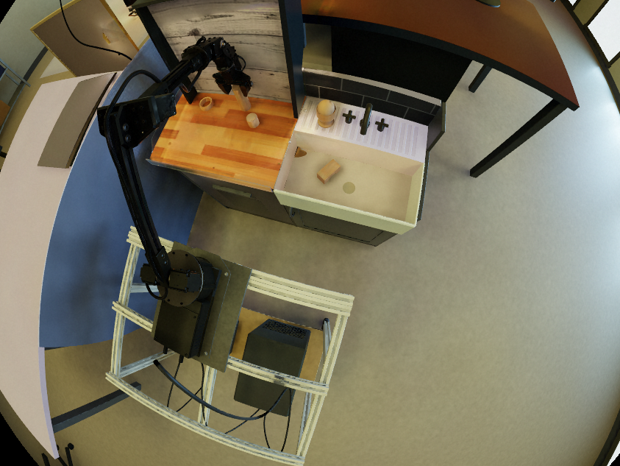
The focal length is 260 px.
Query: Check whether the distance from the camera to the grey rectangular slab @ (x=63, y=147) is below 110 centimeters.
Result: Yes
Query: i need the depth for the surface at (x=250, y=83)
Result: About 51.5 centimeters
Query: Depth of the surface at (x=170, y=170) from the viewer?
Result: About 85.5 centimeters
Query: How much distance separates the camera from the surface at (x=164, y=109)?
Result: About 25.1 centimeters
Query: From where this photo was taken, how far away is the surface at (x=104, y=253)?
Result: About 60.0 centimeters
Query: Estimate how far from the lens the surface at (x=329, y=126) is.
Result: About 61.1 centimeters
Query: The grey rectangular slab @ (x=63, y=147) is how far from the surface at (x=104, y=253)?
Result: About 32.9 centimeters
